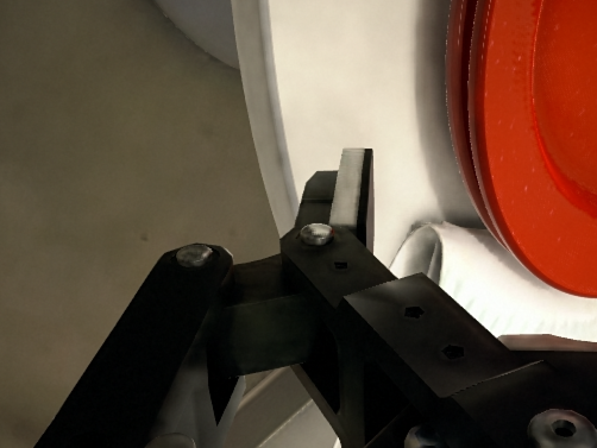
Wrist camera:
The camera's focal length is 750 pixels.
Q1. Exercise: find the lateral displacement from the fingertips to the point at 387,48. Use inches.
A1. 1.3 inches left

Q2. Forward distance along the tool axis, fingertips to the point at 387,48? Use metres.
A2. roughly 0.105 metres

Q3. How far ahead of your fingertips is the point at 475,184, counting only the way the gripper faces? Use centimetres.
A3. roughly 9.9 centimetres

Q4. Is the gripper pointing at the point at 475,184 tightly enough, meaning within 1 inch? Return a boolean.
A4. false

